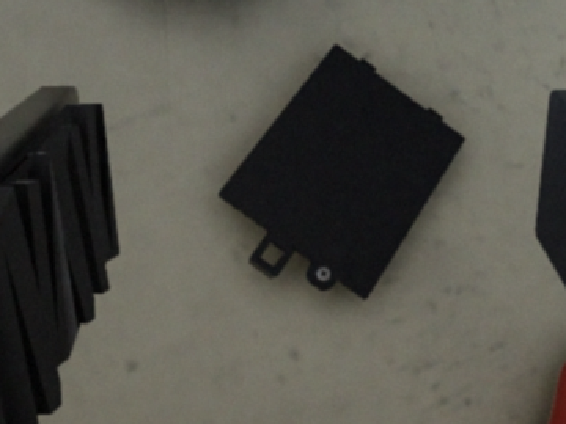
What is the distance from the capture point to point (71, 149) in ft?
0.244

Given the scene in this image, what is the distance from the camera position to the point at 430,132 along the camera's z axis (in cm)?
19.9

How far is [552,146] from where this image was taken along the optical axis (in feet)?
0.268

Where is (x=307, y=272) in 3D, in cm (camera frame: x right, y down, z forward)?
(0.6, 1.4, 18.2)

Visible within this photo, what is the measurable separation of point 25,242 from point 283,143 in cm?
13.0

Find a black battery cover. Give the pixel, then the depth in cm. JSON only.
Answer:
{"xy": [368, 156], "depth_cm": 19.3}

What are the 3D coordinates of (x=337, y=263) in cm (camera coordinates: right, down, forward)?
(1.3, 1.2, 18.4)

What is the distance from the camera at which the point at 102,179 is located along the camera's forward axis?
85 mm

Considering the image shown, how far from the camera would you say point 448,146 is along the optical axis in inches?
7.82

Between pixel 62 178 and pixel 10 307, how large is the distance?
0.052 feet

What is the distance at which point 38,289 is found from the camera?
0.067 m

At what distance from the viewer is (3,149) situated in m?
0.067

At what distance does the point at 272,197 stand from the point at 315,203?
0.035 ft

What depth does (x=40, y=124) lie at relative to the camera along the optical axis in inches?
2.92
